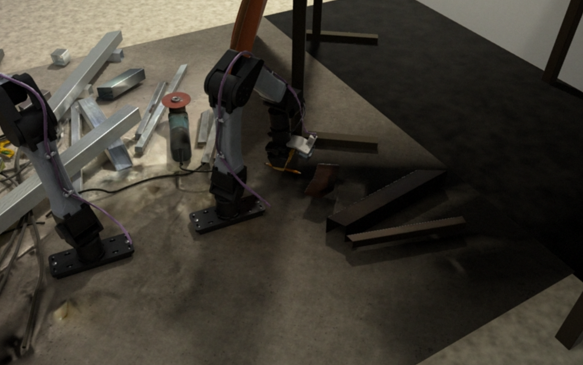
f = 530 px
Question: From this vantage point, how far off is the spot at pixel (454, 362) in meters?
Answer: 1.13

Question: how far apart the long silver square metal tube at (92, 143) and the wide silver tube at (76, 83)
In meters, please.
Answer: 0.40

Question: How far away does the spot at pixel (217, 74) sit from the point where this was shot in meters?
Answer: 1.20

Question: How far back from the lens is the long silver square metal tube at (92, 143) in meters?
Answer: 1.52

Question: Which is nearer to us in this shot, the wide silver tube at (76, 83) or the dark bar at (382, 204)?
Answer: dark bar

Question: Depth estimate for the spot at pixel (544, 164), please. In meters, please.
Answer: 1.64

